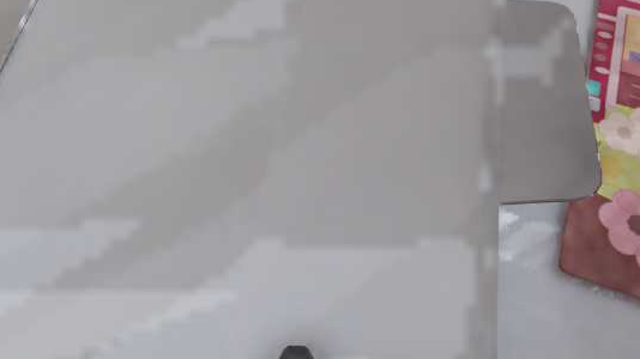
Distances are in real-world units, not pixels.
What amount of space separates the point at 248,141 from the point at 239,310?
1.81 inches

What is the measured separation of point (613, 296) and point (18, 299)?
0.763 ft

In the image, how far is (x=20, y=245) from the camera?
147mm

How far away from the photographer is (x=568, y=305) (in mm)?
235

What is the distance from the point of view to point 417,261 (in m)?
0.118

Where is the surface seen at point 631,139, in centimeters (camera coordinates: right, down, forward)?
(15.0, -2.0, 26.5)

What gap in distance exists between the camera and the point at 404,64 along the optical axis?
5.52 inches

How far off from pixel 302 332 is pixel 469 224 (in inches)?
1.74

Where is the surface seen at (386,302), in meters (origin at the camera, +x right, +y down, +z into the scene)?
(0.014, 0.027, 0.116)

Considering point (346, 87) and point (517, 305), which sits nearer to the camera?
point (346, 87)

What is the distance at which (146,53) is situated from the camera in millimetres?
168

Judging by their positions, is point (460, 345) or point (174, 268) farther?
point (174, 268)

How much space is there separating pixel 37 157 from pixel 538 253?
21.1cm

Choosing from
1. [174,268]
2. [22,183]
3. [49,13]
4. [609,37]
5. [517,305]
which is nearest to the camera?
[174,268]

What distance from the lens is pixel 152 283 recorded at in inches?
5.15

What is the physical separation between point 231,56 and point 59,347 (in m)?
0.096

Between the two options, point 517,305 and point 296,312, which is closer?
point 296,312

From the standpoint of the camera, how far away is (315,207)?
12.9 centimetres

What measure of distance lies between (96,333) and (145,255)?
2.3cm

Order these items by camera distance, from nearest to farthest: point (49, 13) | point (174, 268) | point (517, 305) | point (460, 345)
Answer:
point (460, 345)
point (174, 268)
point (49, 13)
point (517, 305)

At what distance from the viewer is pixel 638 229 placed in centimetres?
24.7

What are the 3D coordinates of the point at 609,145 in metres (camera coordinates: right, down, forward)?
(0.139, -0.017, 0.263)

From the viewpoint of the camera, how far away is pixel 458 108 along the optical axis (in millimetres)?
131
